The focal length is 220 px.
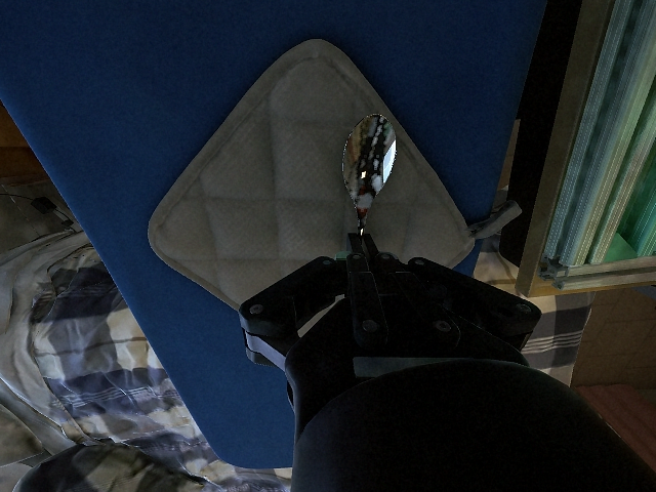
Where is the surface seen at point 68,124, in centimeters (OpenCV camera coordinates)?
(-17.7, -8.3, 14.9)

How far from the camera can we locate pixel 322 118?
0.144m

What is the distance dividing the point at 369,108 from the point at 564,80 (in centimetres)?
26.5

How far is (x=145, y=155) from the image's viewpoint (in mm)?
159

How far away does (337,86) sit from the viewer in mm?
136

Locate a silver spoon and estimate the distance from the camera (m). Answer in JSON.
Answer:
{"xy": [374, 148], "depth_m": 0.139}

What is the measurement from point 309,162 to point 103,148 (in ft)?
0.485

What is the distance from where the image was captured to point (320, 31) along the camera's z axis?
0.132 m

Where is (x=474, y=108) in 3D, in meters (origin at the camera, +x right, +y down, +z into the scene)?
(0.102, -0.096, 0.152)

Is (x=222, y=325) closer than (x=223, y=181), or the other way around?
(x=223, y=181)

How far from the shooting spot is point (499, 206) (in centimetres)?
69.9

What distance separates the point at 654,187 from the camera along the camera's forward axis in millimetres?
234

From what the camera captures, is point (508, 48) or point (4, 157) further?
point (4, 157)

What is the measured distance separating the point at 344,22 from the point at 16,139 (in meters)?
1.232

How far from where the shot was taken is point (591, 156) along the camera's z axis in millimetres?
233

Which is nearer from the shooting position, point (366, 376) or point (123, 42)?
point (366, 376)

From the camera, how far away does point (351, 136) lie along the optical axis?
0.129m

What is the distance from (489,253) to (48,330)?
1.053m
